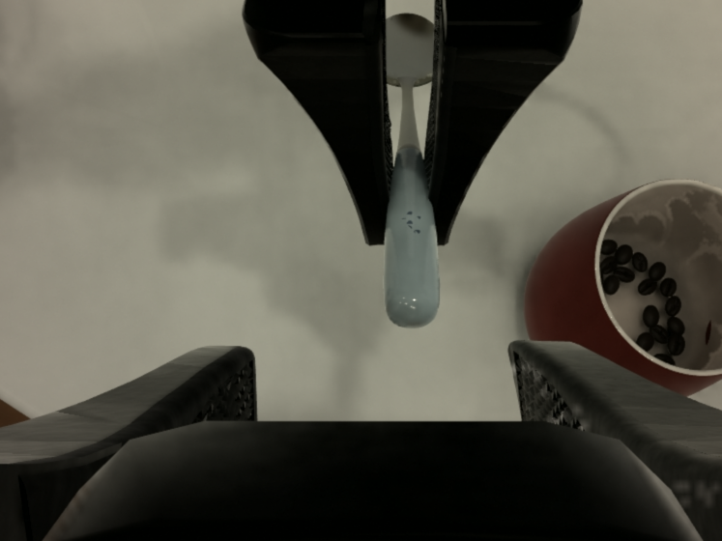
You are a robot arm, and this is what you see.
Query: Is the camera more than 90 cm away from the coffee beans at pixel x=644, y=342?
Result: Nope
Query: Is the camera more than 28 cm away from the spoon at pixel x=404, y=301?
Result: Nope
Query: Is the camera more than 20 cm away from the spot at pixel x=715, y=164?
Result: Yep
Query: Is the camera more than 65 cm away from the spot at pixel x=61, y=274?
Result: Nope
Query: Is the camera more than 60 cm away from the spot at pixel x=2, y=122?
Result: Nope
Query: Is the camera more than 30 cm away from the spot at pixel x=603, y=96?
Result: Yep
